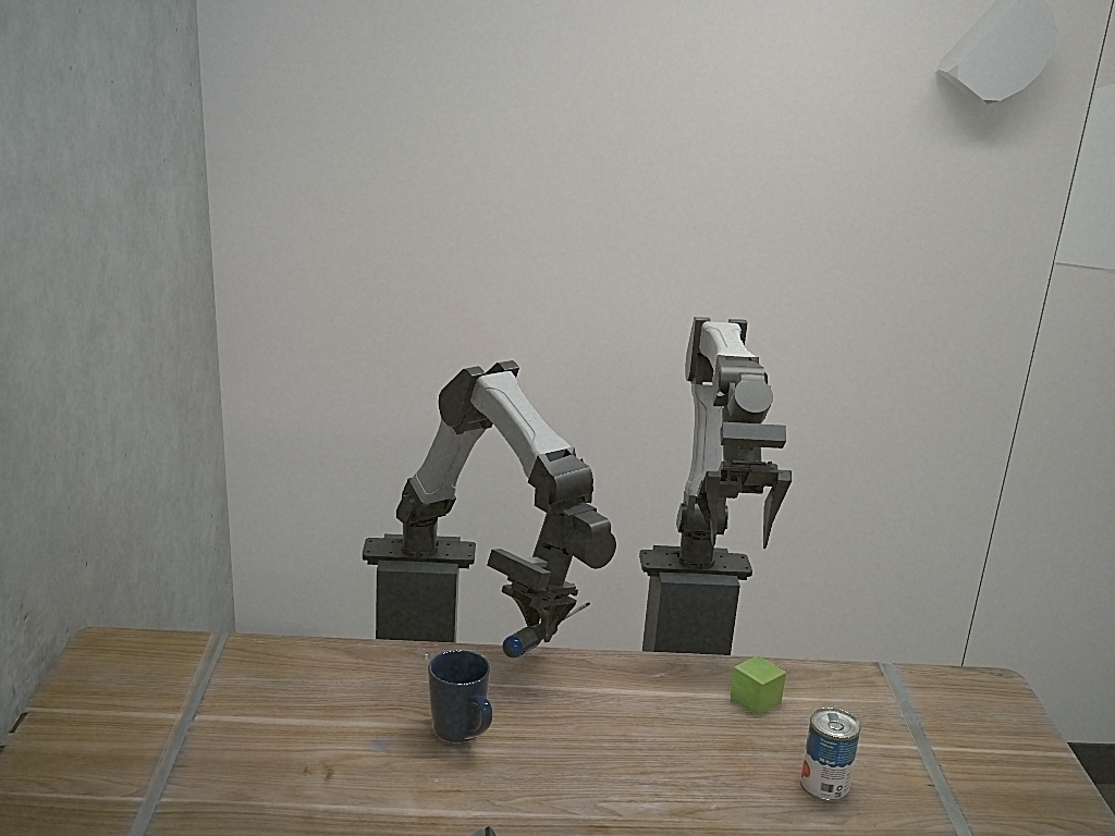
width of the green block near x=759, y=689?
0.08 m

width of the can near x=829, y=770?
0.06 m

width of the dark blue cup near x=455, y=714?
0.08 m

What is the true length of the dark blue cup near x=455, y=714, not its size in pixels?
0.12 m

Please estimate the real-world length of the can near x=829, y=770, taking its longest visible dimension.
0.12 m

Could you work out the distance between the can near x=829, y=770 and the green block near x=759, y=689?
0.19 m

